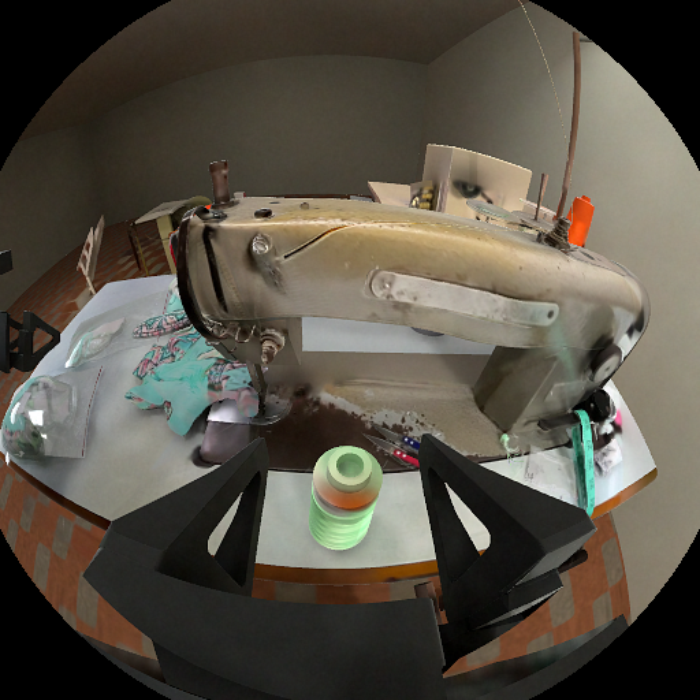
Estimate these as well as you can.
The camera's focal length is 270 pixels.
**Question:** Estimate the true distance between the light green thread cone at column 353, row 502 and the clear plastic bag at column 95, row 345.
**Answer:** ~20.1 in.

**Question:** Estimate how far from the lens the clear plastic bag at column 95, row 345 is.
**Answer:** ~13.1 in.

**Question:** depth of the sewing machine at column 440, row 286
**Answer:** ~6.4 in.

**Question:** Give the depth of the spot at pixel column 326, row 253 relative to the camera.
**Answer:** ~6.1 in.

